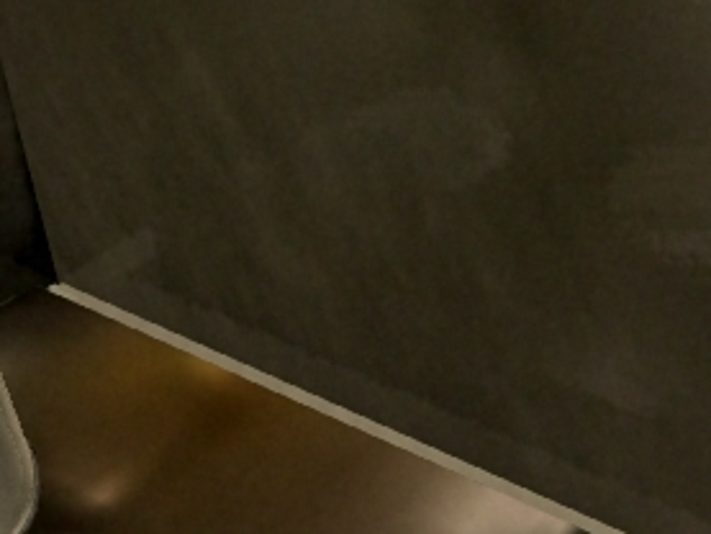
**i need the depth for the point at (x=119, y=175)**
approx. 12 in

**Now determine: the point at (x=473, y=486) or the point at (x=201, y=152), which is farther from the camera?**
the point at (x=201, y=152)

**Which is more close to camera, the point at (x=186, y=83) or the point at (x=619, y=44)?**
the point at (x=619, y=44)

